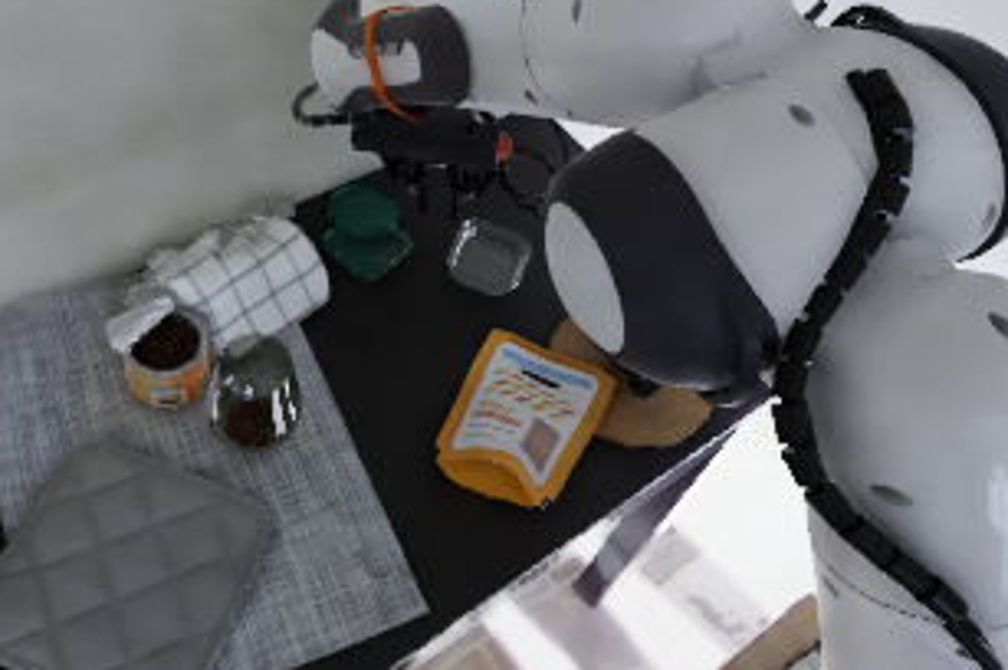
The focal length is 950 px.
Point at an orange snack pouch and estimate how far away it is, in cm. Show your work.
Location: (507, 445)
Endpoints: (459, 394), (580, 450)
Span in pixels = sqrt((580 - 459)**2 + (450 - 394)**2) = 133 px
True span ~ 13.4 cm
Distance = focal length * true span / span in pixels = 950 * 13.4 / 133 = 95.7 cm
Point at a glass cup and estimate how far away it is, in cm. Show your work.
Location: (247, 418)
Endpoints: (254, 332), (254, 456)
Span in pixels = 456 - 332 = 124 px
True span ~ 11.5 cm
Distance = focal length * true span / span in pixels = 950 * 11.5 / 124 = 88.1 cm
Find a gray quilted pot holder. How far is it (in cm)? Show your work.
Location: (93, 563)
Endpoints: (10, 538), (229, 626)
Span in pixels = sqrt((229 - 10)**2 + (626 - 538)**2) = 236 px
True span ~ 21.4 cm
Distance = focal length * true span / span in pixels = 950 * 21.4 / 236 = 86.1 cm
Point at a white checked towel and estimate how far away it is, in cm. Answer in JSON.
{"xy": [218, 267], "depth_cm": 97.8}
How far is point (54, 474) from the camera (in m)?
0.893
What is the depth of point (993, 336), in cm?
32.5
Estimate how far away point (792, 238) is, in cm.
35.9
